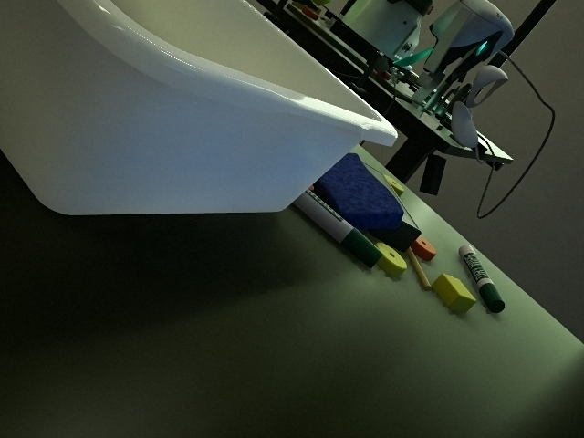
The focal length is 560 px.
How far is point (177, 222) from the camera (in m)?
0.326
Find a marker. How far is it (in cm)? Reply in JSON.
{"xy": [333, 220], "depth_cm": 45.1}
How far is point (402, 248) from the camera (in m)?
0.540
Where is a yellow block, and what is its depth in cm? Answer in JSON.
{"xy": [456, 296], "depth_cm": 49.0}
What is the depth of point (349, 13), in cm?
117.6
